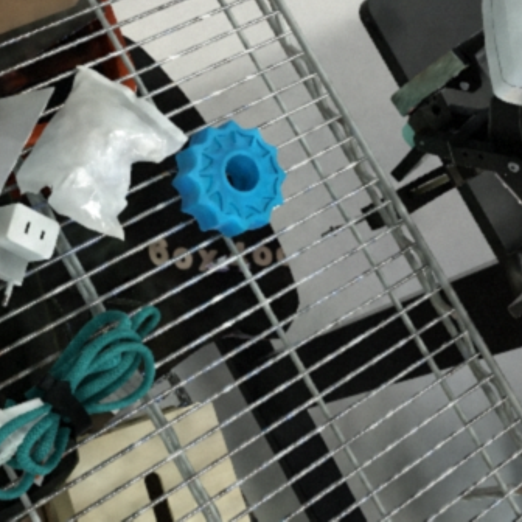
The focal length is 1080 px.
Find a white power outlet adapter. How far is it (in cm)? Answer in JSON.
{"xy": [10, 227], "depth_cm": 71.7}
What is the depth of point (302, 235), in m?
1.650
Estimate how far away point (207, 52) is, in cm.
168.8
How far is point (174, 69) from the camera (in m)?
1.660
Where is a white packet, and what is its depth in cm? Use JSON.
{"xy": [87, 134], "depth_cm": 76.6}
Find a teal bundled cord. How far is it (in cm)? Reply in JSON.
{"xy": [117, 384], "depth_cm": 72.8}
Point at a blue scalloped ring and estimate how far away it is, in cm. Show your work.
Position in the image: (241, 159)
Edge pixels: (209, 126), (248, 229)
Size in the image = sqrt((248 - 209)^2 + (229 - 126)^2) = 110 px
Physical size ≈ 8.1 cm
Depth = focal length * physical size / size in the image = 1080 * 8.1 / 110 = 79.5 cm
